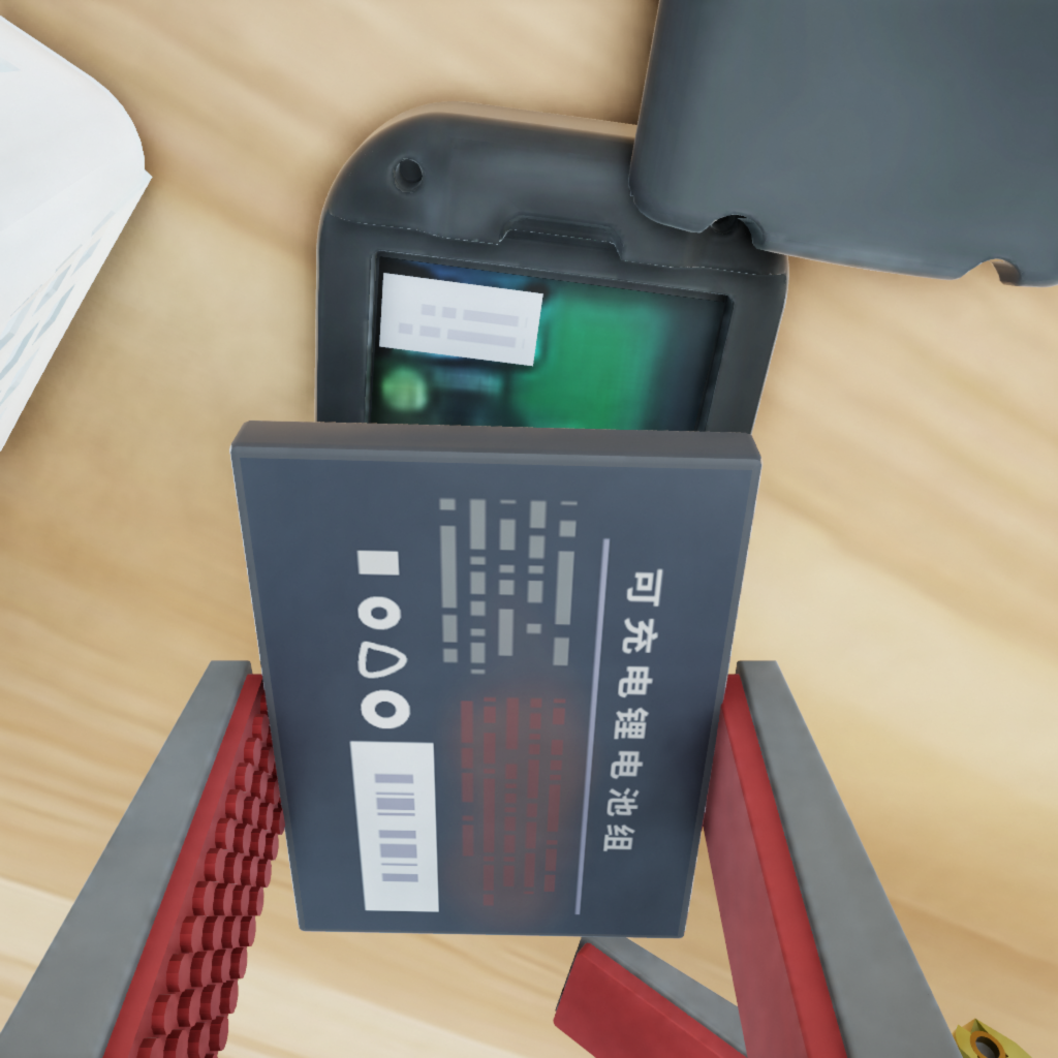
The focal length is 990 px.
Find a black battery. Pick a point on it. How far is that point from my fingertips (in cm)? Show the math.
Where the fingertips would meet: pixel (495, 730), depth ≈ 12.4 cm
Black battery: pixel (400, 609), depth ≈ 10.5 cm
Ahead = object depth − fingertip depth = 10.5 − 12.4 = -1.9 cm
Right of the fingertips ≈ -1.0 cm
Down from the fingertips ≈ -1.7 cm
Straight-line distance = √(ahead² + right² + down²) = √((-1.9)² + (-1.0)² + (-1.7)²) = 2.7 cm
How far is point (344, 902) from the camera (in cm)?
13.0
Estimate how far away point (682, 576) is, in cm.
10.3
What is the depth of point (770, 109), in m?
0.126
